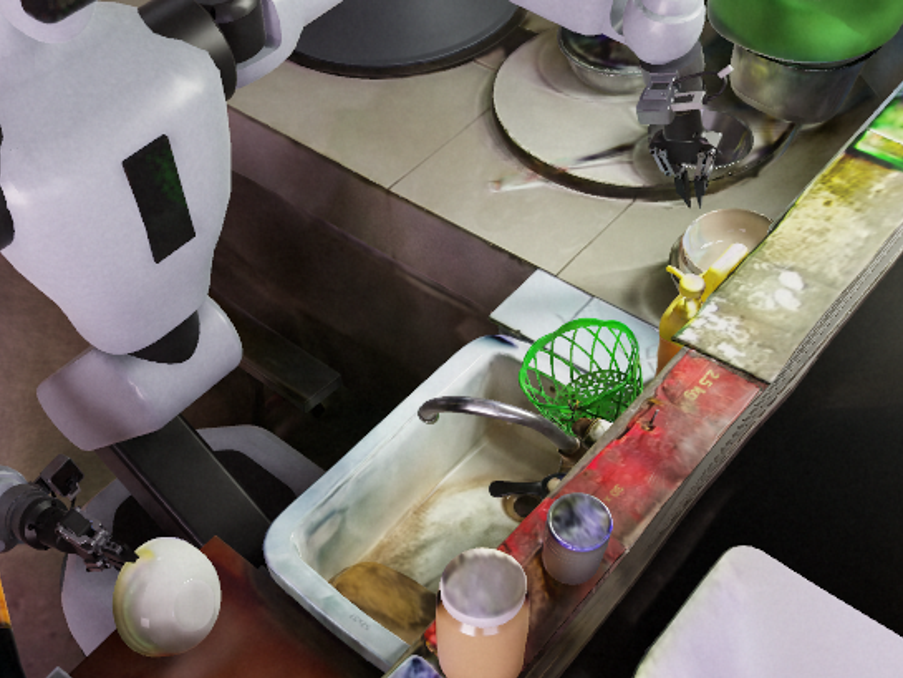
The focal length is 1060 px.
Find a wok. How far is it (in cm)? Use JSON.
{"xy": [0, 632], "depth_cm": 107.6}
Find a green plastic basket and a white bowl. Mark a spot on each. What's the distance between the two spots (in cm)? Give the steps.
Green plastic basket: pixel (593, 405), depth: about 123.8 cm
White bowl: pixel (144, 597), depth: about 122.6 cm
Difference in the image plane: about 56.8 cm
Depth difference = 123.8 - 122.6 = 1.2 cm
Distance = sqrt(difference in the image plane^2 + depth difference^2) = sqrt(56.8^2 + 1.2^2) = 56.8 cm
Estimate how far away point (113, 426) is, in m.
1.536
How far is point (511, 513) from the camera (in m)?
1.559
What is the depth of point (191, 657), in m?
1.311
